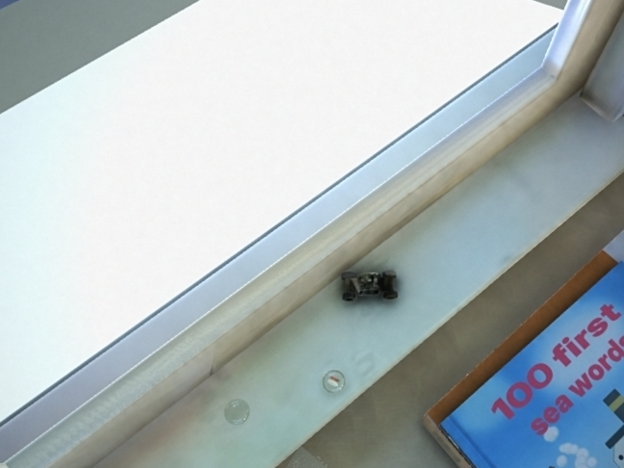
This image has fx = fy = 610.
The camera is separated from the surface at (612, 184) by 0.576 m.
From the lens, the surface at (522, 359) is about 0.460 m away.
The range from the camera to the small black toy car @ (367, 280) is 0.467 m.
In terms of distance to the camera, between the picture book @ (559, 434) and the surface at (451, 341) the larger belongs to the surface at (451, 341).
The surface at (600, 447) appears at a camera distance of 0.431 m.
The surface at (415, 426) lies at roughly 0.510 m from the camera.
